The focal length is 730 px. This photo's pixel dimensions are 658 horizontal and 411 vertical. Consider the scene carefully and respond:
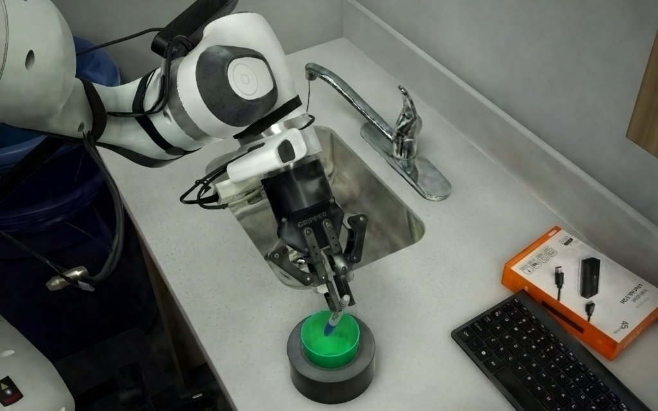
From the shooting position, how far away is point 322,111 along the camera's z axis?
146.6cm

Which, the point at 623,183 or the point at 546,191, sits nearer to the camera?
the point at 623,183

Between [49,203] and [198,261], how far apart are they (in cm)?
62.0

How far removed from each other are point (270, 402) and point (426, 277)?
317 millimetres

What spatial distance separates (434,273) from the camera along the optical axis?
1129mm

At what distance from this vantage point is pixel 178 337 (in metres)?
1.950

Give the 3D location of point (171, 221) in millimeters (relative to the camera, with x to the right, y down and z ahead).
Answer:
(-269, 27, 1237)

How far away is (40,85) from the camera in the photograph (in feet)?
1.815

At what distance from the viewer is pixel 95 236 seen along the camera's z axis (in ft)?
5.829

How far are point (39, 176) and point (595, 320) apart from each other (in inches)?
46.21

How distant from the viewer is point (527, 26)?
1.142 m

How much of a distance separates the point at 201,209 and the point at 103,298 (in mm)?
791

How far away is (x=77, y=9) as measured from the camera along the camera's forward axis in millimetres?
1857

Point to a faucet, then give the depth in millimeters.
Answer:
(428, 175), 1280 millimeters

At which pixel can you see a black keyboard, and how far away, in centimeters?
(491, 339), 101.4 centimeters

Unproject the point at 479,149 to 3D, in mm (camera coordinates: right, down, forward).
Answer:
(282, -104, 1356)

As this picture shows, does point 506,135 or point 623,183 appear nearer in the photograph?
point 623,183

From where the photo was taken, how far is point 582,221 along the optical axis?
46.01 inches

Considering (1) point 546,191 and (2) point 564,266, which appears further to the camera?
(1) point 546,191
